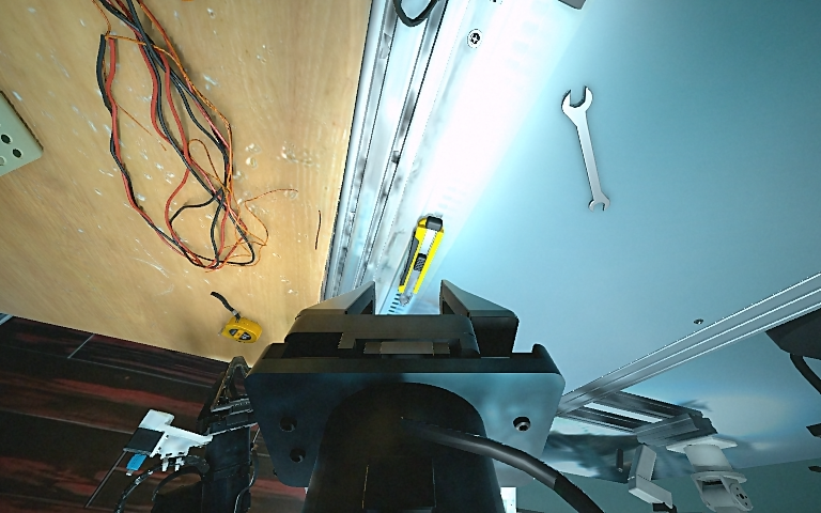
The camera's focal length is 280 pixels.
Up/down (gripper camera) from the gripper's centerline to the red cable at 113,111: up
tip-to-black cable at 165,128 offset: left by 23 cm, then up by 10 cm, then forward by 13 cm
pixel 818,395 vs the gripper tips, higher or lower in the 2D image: lower
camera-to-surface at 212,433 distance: 38 cm
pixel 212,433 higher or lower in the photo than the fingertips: lower
